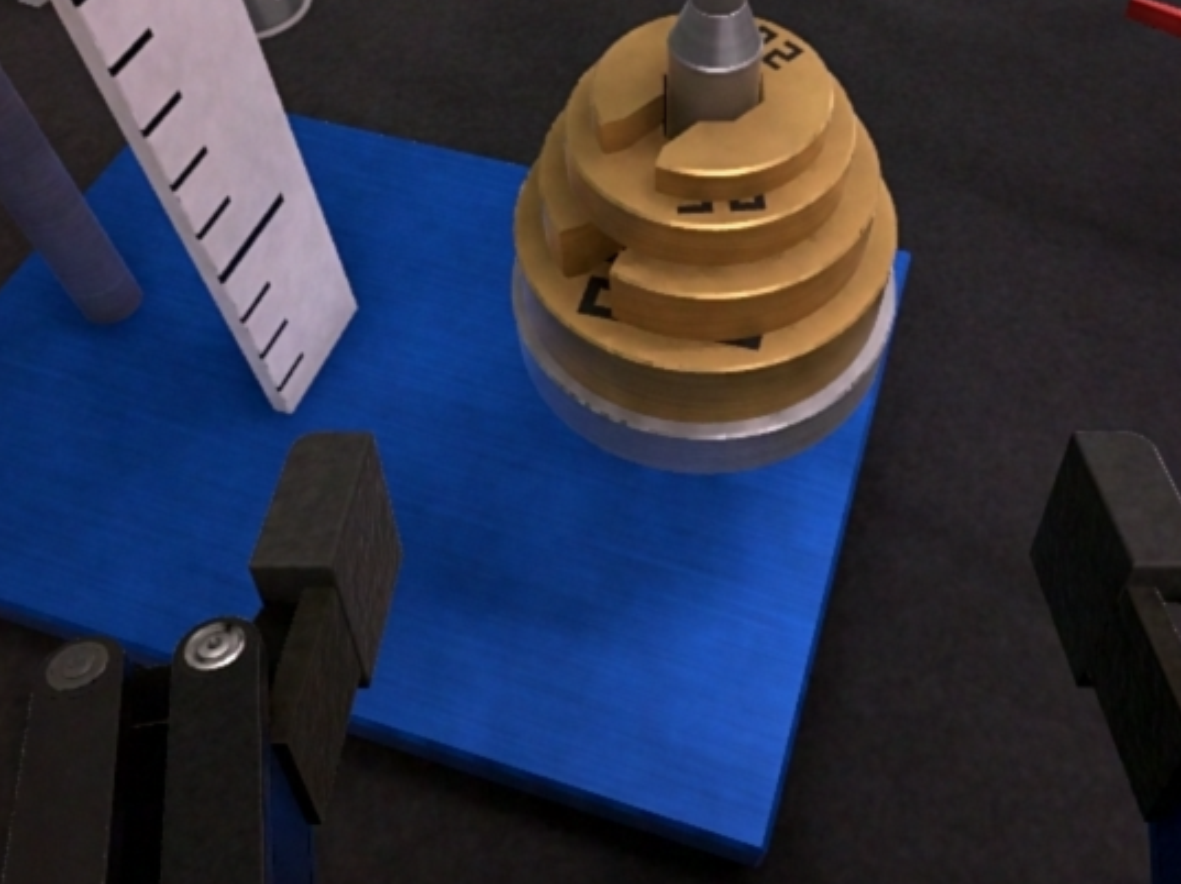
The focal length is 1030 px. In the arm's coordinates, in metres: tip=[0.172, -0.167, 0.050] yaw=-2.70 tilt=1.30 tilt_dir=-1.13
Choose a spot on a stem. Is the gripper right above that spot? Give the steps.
Stem: at (707, 23)
Spot straight below the gripper: (698, 707)
Offset right in the image ≈ -0.001 m
Offset up in the image ≈ 0.045 m
Image right, in the arm's axes = (cos(yaw), sin(yaw)) = (cos(-2.70), sin(-2.70)) = (-0.904, -0.427)
Image up, in the arm's axes = (-sin(yaw), cos(yaw)) = (0.427, -0.904)
Move = offset right * image right + offset up * image up = -0.001 * (-0.904, -0.427) + 0.045 * (0.427, -0.904) = (0.020, -0.040) m
New position = tip + move = (0.172, -0.167) + (0.020, -0.040) = (0.192, -0.207) m
Length of the move = sqrt(0.020^2 + (-0.040)^2) = 0.045 m
Lined up (within 0.02 m)? 0.045 >= 0.02, so no
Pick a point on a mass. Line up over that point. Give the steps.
Mass: at (616, 372)
Spot straight below the gripper: (698, 707)
Offset right in the image ≈ -0.012 m
Offset up in the image ≈ 0.024 m
Image right, in the arm's axes = (cos(yaw), sin(yaw)) = (cos(-2.70), sin(-2.70)) = (-0.904, -0.427)
Image up, in the arm's axes = (-sin(yaw), cos(yaw)) = (0.427, -0.904)
Move = offset right * image right + offset up * image up = -0.012 * (-0.904, -0.427) + 0.024 * (0.427, -0.904) = (0.021, -0.017) m
New position = tip + move = (0.172, -0.167) + (0.021, -0.017) = (0.193, -0.184) m
Length of the move = sqrt(0.021^2 + (-0.017)^2) = 0.027 m
Lined up before the move (within 0.02 m)? 0.027 >= 0.02, so no
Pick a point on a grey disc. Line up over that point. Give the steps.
Grey disc: at (737, 454)
Spot straight below the gripper: (698, 707)
Offset right in the image ≈ 0.004 m
Offset up in the image ≈ 0.020 m
Image right, in the arm's axes = (cos(yaw), sin(yaw)) = (cos(-2.70), sin(-2.70)) = (-0.904, -0.427)
Image up, in the arm's axes = (-sin(yaw), cos(yaw)) = (0.427, -0.904)
Move = offset right * image right + offset up * image up = 0.004 * (-0.904, -0.427) + 0.020 * (0.427, -0.904) = (0.005, -0.020) m
New position = tip + move = (0.172, -0.167) + (0.005, -0.020) = (0.177, -0.187) m
Length of the move = sqrt(0.005^2 + (-0.020)^2) = 0.021 m
Lined up before the move (within 0.02 m)? 0.021 >= 0.02, so no
